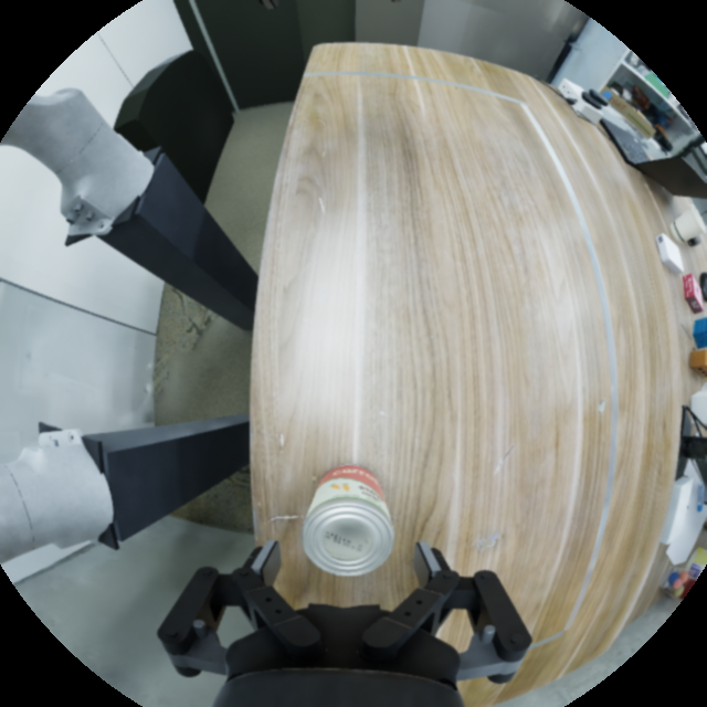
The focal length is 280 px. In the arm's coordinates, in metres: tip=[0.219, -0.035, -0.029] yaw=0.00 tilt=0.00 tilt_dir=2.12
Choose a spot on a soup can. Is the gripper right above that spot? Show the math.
Soup can: at (347, 493)
Spot straight below the gripper: (347, 543)
Offset right in the image: about 0.000 m
Offset up in the image: about 0.034 m
Image right, in the arm's axes = (cos(yaw), sin(yaw)) = (cos(0.00), sin(0.00)) = (1.000, 0.000)
Image up, in the arm's axes = (-sin(yaw), cos(yaw)) = (0.000, 1.000)
Move = offset right * image right + offset up * image up = 0.000 * (1.000, 0.000) + 0.034 * (0.000, 1.000) = (0.000, 0.034) m
New position = tip + move = (0.219, -0.035) + (0.000, 0.034) = (0.219, -0.001) m
Length of the move = sqrt(0.000^2 + 0.034^2) = 0.034 m
Lined up (within 0.02 m)? 0.034 >= 0.02, so no
